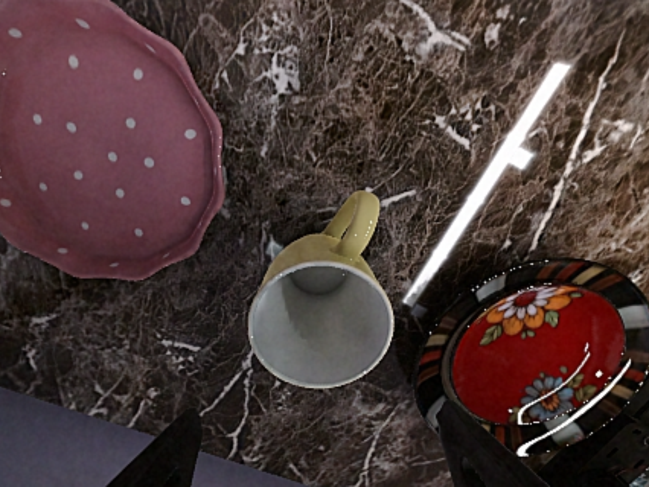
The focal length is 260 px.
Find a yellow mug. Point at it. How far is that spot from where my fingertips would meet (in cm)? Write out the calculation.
Where the fingertips would meet: at (319, 418), depth: about 8.9 cm
Yellow mug: at (332, 320), depth: about 20.8 cm
Ahead = object depth - fingertip depth = 20.8 - 8.9 = 11.9 cm
Right of the fingertips: about 1.2 cm
Down from the fingertips: about 0.2 cm
Straight-line distance = sqrt(ahead^2 + right^2 + down^2) = sqrt(11.9^2 + 1.2^2 + 0.2^2) = 12.0 cm
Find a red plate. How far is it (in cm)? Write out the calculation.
Location: (561, 343)
Opposite edges: (451, 387), (621, 319)
Size in pixels = sqrt((621 - 451)^2 + (387 - 319)^2) = 183 px
Real size: about 16.0 cm
Depth = focal length * real size / size in pixels = 260 * 16.0 / 183 = 22.7 cm
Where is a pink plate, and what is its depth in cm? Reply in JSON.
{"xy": [145, 180], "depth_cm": 20.7}
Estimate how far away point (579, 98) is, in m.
0.205
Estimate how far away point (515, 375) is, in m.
0.259
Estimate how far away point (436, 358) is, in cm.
24.7
